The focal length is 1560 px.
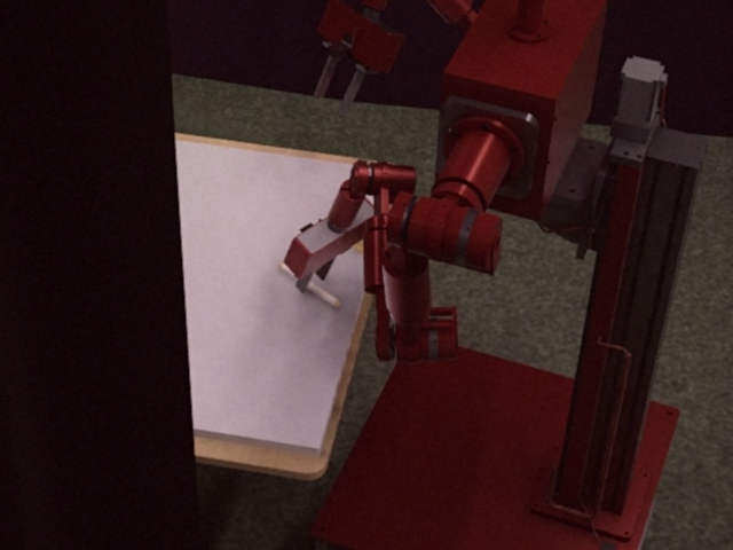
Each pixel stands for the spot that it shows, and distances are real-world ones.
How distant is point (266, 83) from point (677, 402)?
58.96 inches

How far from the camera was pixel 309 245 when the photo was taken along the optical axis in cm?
253.2

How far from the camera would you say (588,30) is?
91.51 inches

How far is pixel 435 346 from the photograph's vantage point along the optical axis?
2359mm

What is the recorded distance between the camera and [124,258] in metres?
0.996

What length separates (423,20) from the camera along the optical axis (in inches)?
159.39

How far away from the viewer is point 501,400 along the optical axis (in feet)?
10.116

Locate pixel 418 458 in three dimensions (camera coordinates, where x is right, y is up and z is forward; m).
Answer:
(0.099, -0.348, 2.964)

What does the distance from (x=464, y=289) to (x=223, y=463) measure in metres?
1.364

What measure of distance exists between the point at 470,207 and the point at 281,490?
1.301 m

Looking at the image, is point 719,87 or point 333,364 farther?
point 719,87

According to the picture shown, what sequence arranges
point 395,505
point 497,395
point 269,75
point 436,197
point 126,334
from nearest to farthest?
1. point 126,334
2. point 436,197
3. point 395,505
4. point 497,395
5. point 269,75

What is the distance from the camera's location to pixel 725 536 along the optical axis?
3.186 meters

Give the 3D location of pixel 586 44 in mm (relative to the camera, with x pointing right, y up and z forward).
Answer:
(328, 343, 2326)

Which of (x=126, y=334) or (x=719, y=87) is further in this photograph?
(x=719, y=87)

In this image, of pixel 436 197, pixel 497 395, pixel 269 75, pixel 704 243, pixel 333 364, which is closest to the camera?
pixel 436 197

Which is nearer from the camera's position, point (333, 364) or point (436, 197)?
point (436, 197)

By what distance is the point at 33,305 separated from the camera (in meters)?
1.032

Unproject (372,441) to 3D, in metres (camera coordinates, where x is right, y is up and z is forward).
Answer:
(0.012, -0.319, 2.992)

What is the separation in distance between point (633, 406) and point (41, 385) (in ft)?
5.735

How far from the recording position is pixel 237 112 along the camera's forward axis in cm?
420.4

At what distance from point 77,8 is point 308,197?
2.034 metres

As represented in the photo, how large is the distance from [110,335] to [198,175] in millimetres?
1919
